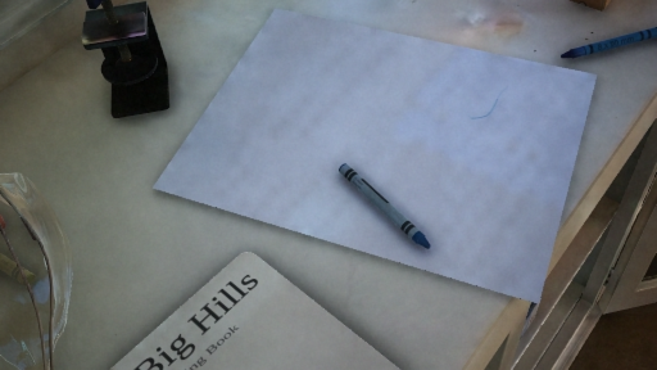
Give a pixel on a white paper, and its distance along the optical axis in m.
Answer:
(476,139), 0.534 m

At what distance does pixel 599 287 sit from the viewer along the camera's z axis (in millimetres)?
1480

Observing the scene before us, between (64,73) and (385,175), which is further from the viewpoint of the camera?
(64,73)

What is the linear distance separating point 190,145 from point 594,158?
29.7 centimetres

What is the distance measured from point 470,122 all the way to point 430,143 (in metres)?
0.04

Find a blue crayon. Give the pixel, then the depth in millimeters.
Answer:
(383, 207), 493 millimeters

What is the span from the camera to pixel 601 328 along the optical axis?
5.265 feet

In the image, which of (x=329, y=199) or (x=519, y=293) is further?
(x=329, y=199)

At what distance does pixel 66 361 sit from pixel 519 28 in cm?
43.5

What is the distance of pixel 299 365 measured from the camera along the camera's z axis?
41.8 centimetres

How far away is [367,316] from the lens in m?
0.45

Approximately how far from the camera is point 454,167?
1.701 feet

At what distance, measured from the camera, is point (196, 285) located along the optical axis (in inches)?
18.68

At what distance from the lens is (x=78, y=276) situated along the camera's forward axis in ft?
1.59

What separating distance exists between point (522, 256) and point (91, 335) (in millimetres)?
281

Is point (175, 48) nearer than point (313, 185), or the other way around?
point (313, 185)

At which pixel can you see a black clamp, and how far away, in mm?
(136, 40), 527 mm

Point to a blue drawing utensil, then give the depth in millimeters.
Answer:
(576, 54), 577 millimeters

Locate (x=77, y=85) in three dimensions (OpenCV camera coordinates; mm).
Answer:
(-210, -83, 604)

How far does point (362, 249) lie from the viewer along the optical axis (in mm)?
480

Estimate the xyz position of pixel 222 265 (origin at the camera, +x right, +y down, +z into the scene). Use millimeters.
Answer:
(-71, 54, 483)
